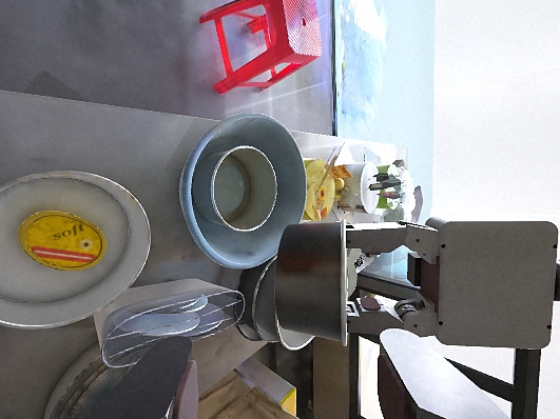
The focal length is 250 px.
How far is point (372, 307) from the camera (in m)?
0.318
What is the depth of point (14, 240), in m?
0.327
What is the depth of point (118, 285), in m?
0.374
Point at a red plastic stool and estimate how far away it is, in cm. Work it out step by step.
Position in the image: (300, 52)
Endpoints: (222, 56), (318, 17)
Size in pixels = sqrt((318 - 222)^2 + (56 - 17)^2) = 104 px
Real size ≈ 48.3 cm
Distance from the camera = focal length * real size / size in pixels = 250 * 48.3 / 104 = 116.1 cm
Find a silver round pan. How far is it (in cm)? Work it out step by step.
Position in the image: (312, 253)
Endpoints: (310, 223), (310, 334)
Size in pixels = 334 - 223 = 111 px
Real size ≈ 12.8 cm
Distance from the camera = focal length * real size / size in pixels = 250 * 12.8 / 111 = 28.8 cm
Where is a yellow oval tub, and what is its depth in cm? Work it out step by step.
Position in the image: (62, 237)
Endpoints: (52, 268), (70, 213)
Size in pixels = sqrt((70 - 52)^2 + (268 - 213)^2) = 58 px
Real size ≈ 7.1 cm
Distance from the camera = focal length * real size / size in pixels = 250 * 7.1 / 58 = 30.6 cm
